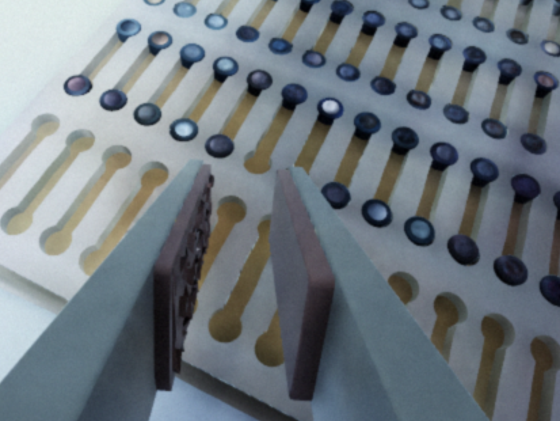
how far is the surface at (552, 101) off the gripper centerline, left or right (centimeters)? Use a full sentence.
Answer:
Laterally, the surface at (552, 101) lies away from the gripper tips by 12.9 centimeters to the right.
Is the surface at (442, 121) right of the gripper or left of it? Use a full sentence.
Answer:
Aligning the TCP with the surface at (442, 121) requires a shift to the right.
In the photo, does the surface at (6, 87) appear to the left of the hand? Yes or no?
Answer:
yes
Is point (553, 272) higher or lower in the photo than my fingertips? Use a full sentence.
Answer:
Point (553, 272) is lower in the photo.
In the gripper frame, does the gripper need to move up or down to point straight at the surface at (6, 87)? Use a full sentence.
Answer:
In the gripper's frame, pointing straight at the surface at (6, 87) requires the gripper to move up.
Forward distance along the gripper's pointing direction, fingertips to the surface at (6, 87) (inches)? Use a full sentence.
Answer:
In the gripper's forward direction, the gap from the tips to the surface at (6, 87) measures 2.9 inches.
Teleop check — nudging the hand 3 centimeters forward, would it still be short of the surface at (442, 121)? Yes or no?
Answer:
yes
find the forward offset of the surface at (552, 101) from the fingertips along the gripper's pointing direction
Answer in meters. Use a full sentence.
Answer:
In the gripper's forward direction, the gap from the tips to the surface at (552, 101) measures 0.080 meters.
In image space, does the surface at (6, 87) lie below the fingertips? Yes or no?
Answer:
No.
